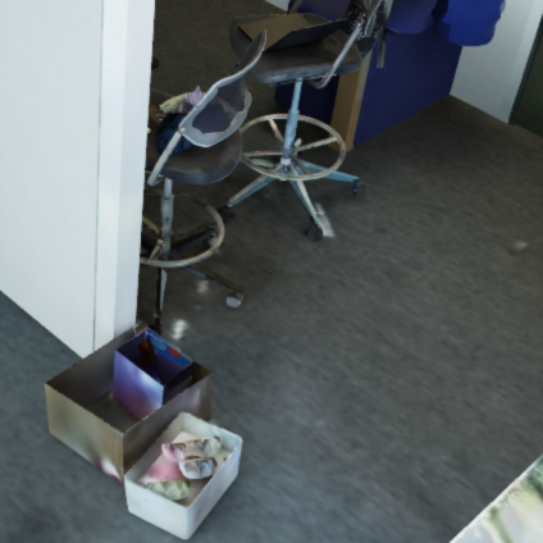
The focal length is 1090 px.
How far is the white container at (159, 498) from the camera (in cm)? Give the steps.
Physical size ≈ 41.6 cm
Edge pixels: (146, 521), (218, 426)
Apparent size = √((218 − 146)² + (521 − 426)²) = 119 px
Distance = focal length × physical size / apparent size = 1090 × 41.6 / 119 = 381.0 cm
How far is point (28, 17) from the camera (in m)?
3.523
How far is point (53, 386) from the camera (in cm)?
385.6
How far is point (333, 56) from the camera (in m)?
4.531
